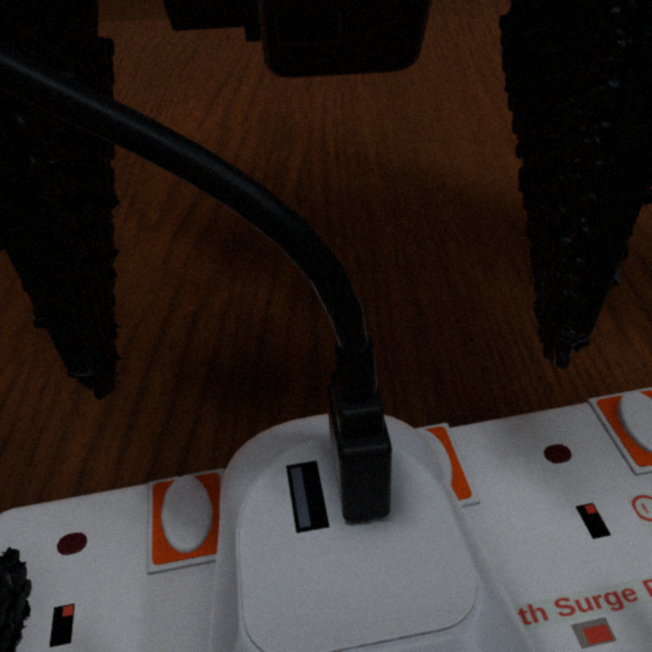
- Estimate depth: the point at [285, 165].
- 305 mm or so.
- Given the black usb charging cable at [267, 206] and the point at [426, 279], return the one farther from the camera.
- Farther: the point at [426, 279]
- Depth to the point at [378, 225], please.
- The point at [378, 225] sits about 265 mm away.
- What's the range from the camera to the point at [176, 388]?
- I'd estimate 205 mm.
- What's the z-distance of the point at [160, 546] from the camera?
- The camera is 137 mm from the point at [160, 546].
